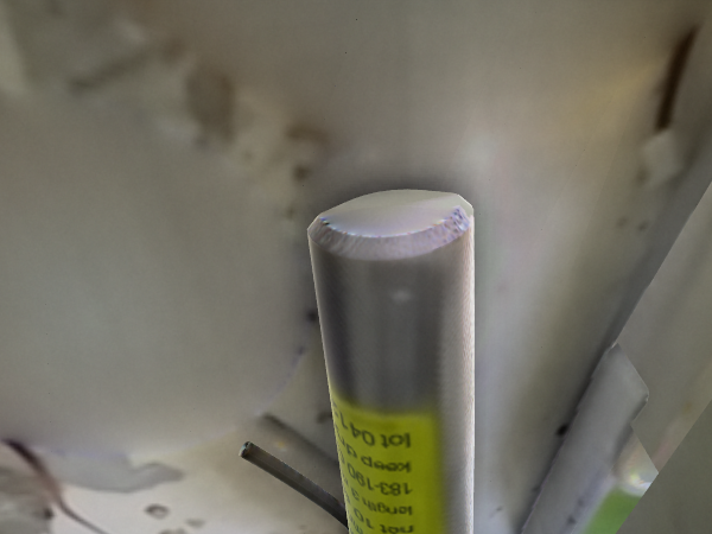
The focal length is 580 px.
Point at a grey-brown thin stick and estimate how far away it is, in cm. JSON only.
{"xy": [316, 493], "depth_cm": 9.4}
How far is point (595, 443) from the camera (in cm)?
9.7
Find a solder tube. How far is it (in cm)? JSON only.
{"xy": [393, 494], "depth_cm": 7.4}
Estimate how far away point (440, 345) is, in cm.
6.5
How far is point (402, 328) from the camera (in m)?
0.062
